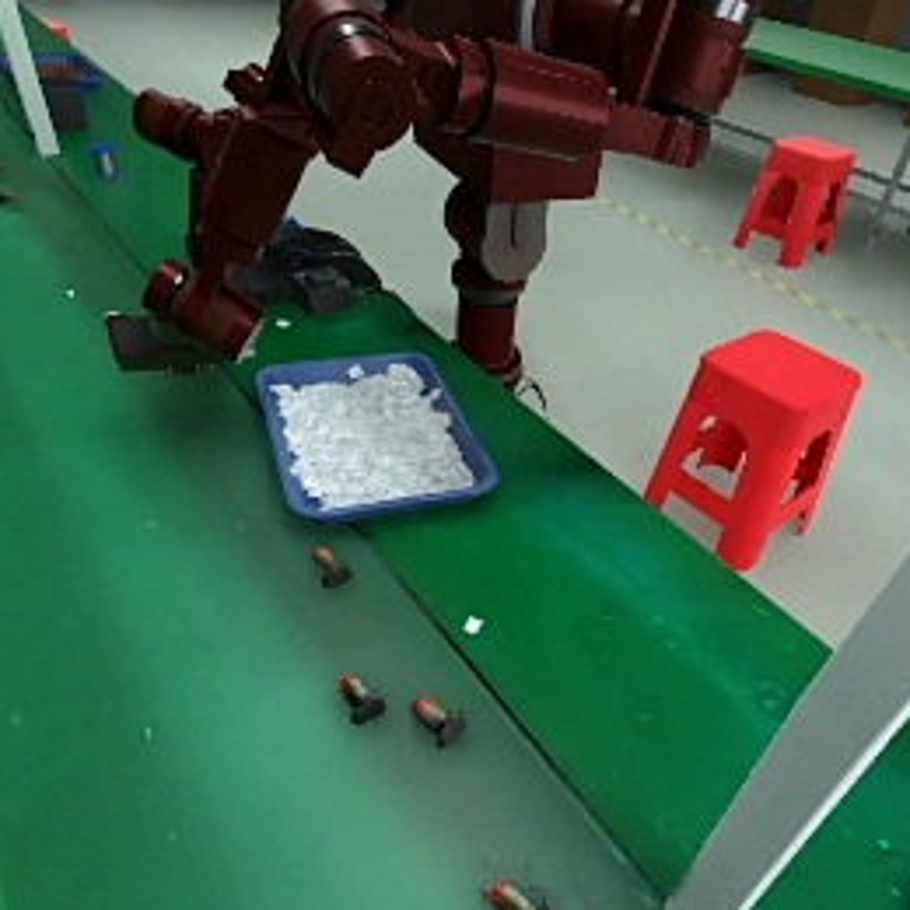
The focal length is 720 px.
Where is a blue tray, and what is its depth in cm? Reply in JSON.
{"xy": [425, 369], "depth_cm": 106.4}
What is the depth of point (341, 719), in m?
0.654
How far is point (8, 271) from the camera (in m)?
1.221
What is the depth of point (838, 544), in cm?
211.5
